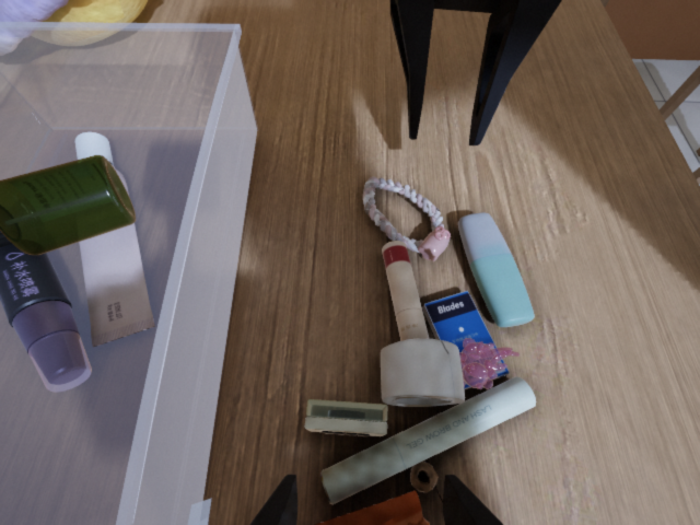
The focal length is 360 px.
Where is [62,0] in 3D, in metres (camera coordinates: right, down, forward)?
(-0.205, -0.187, 0.259)

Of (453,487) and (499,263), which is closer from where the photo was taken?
(453,487)

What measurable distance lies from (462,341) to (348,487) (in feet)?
0.306

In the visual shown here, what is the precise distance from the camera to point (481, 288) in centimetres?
21.5

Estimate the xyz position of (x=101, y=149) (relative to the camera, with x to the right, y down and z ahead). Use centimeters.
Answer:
(-16.8, -7.7, 24.6)

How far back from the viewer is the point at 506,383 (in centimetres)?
18.7

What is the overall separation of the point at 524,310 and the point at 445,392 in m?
0.078

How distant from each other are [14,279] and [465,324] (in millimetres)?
244

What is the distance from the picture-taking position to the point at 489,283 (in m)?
0.211

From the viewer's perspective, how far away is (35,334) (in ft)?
0.592

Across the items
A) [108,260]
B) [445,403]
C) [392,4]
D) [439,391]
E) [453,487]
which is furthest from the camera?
[108,260]

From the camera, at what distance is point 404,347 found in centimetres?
17.0

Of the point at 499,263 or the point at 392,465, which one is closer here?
the point at 392,465

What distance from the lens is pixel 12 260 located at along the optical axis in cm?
19.7

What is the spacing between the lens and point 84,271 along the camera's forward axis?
0.217 metres

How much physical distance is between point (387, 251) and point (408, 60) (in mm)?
101

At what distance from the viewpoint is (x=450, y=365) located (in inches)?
6.53
